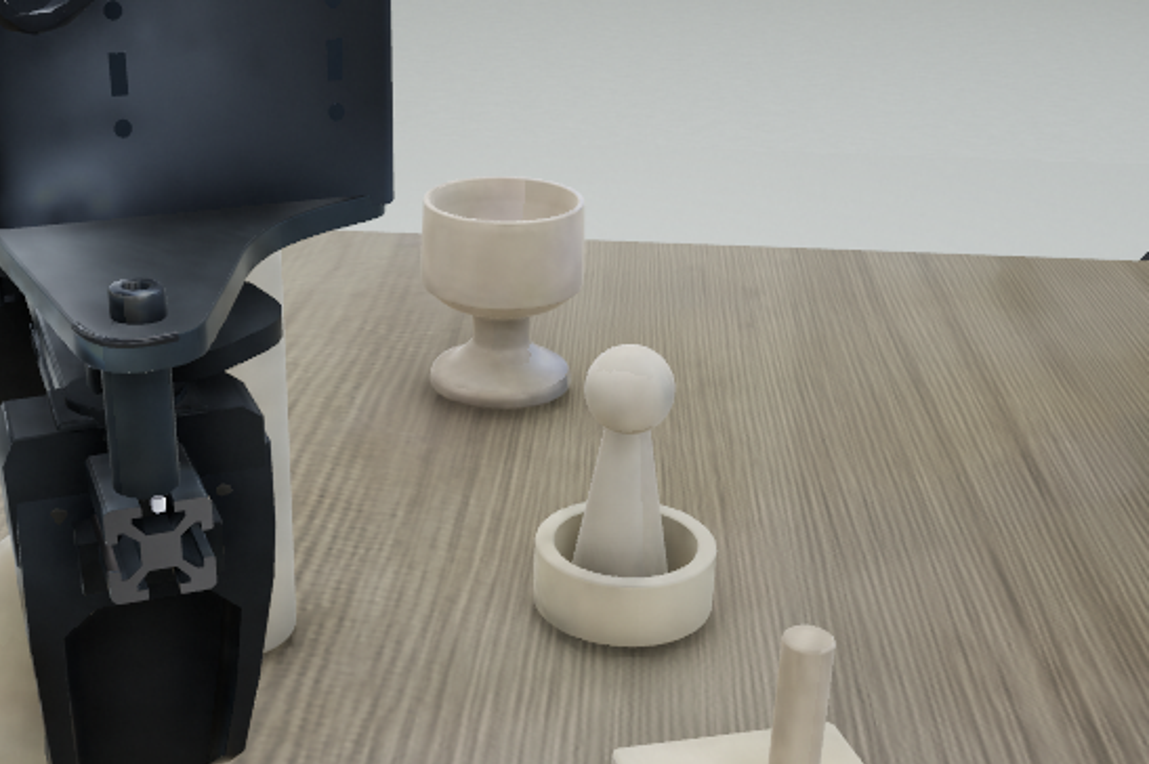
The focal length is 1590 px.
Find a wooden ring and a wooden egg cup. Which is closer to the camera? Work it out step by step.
Wooden ring: at (599, 607), depth: about 34.7 cm
Wooden egg cup: at (524, 267), depth: about 44.3 cm
Compare the depths: 34.7 < 44.3
Answer: wooden ring
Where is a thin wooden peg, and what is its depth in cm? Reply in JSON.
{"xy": [816, 664], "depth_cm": 26.6}
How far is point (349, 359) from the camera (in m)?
0.499
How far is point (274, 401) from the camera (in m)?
0.325
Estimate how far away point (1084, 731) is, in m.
0.325
